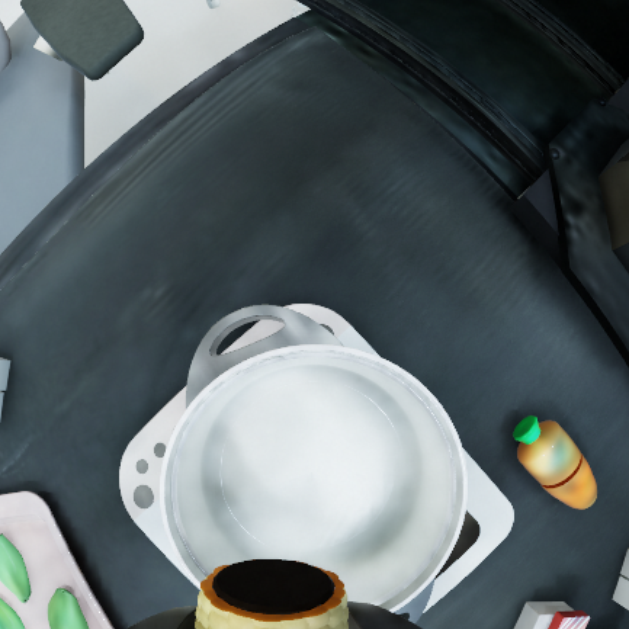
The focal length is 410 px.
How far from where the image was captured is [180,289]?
0.773 ft

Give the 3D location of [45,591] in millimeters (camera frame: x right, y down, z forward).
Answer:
(-185, 195, 195)

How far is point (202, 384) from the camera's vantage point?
0.15 m

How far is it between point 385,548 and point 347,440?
2.23 inches

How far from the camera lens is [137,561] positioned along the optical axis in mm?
207

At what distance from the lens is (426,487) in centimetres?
16.9

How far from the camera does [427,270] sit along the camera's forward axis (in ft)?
0.80

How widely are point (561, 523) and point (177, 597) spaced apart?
0.845 feet

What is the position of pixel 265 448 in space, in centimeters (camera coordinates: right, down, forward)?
(-2.3, 6.4, 18.8)

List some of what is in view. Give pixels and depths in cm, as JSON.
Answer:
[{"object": "white pot", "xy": [313, 485], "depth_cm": 18.5}, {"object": "green toy corn husk leaf", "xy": [60, 609], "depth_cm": 18.5}, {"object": "toy carrot", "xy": [559, 452], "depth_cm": 19.5}]

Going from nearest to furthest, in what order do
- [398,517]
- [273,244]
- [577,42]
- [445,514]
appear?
1. [445,514]
2. [398,517]
3. [273,244]
4. [577,42]

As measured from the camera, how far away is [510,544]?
0.22 m

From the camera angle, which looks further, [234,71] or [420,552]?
[234,71]

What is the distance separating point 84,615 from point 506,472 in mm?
297

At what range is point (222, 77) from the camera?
0.863ft

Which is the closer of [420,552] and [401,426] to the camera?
[420,552]

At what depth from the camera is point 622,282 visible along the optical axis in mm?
207

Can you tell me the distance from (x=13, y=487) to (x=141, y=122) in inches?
10.85
